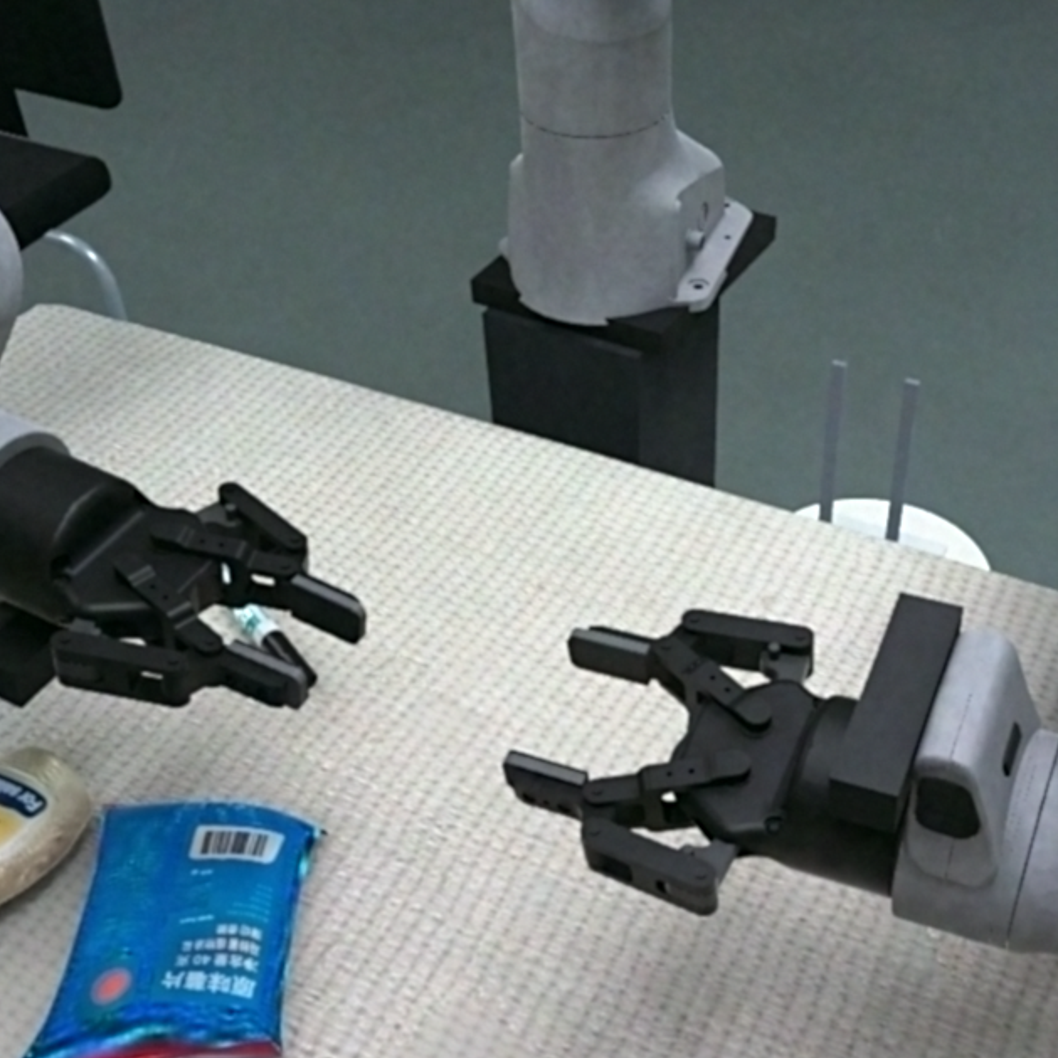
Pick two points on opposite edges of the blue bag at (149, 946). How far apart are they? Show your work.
True size ≈ 10.6 cm
Endpoints: (75, 931), (287, 974)
Apparent size = sqrt((287 - 75)^2 + (974 - 931)^2) = 216 px
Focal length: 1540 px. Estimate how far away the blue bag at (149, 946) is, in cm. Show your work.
Distance = focal length * true size / apparent size = 1540 * 10.6 / 216 = 75.6 cm
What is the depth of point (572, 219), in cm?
112.6
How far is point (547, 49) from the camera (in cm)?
104.6
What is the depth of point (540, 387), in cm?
123.0
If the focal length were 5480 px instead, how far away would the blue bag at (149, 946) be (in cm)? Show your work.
Distance = focal length * true size / apparent size = 5480 * 10.6 / 216 = 268.9 cm
